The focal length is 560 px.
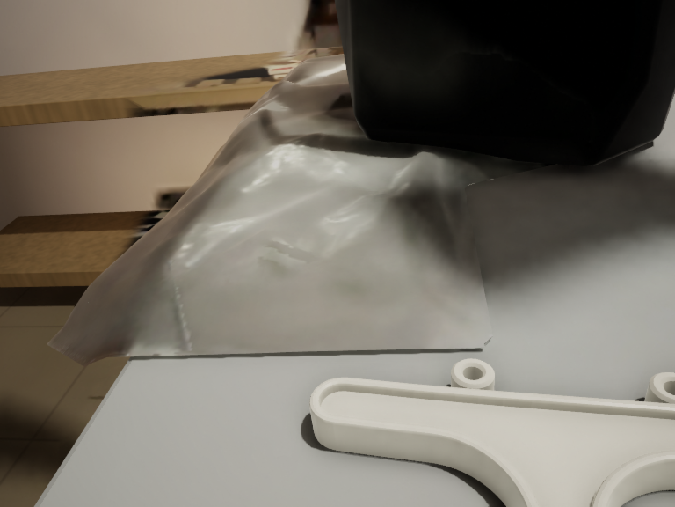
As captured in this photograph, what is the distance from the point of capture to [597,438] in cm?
12.4

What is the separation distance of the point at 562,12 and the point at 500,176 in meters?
0.074

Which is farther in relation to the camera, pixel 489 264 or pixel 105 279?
pixel 105 279

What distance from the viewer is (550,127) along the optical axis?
0.242 metres

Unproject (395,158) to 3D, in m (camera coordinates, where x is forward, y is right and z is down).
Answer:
(0.275, 0.029, -0.046)

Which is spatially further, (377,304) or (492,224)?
(492,224)

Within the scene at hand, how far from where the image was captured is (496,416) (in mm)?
132

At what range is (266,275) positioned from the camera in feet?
0.627

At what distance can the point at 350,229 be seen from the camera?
215 millimetres

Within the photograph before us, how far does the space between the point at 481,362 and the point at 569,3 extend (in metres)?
0.152

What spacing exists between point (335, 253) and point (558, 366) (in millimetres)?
85

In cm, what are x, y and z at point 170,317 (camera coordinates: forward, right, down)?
(18.5, -5.5, 2.1)

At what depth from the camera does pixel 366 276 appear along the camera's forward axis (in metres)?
0.191

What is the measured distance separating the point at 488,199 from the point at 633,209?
0.187 feet

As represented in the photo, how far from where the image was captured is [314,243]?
0.211 meters

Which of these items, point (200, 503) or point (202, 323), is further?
point (202, 323)

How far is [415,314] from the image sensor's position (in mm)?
173
